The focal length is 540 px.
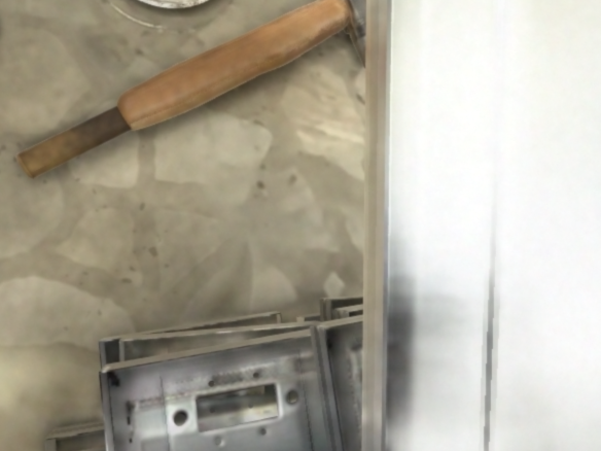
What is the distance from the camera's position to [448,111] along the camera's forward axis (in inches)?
4.78

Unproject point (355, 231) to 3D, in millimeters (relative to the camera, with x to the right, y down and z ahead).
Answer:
(52, 5, 506)

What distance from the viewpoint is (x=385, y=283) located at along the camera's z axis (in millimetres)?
98

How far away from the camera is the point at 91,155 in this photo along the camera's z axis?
18.34 inches

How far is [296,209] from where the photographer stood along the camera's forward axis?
49.7cm

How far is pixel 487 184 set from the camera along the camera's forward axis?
0.12 meters

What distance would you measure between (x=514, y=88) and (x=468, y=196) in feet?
0.09

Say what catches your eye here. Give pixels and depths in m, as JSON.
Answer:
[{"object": "hammer", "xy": [188, 84], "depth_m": 0.453}]

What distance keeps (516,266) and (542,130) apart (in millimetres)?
32

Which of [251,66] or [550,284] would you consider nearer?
[550,284]

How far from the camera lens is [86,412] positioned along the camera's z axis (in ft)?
1.46

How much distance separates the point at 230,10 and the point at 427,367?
17.87 inches

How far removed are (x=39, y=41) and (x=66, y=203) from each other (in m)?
0.14

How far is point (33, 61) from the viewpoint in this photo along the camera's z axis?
465mm

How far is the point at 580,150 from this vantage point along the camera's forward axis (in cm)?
12.1

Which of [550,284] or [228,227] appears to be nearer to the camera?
[550,284]

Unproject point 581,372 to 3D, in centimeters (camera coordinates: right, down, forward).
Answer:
(6.7, 3.5, 12.7)
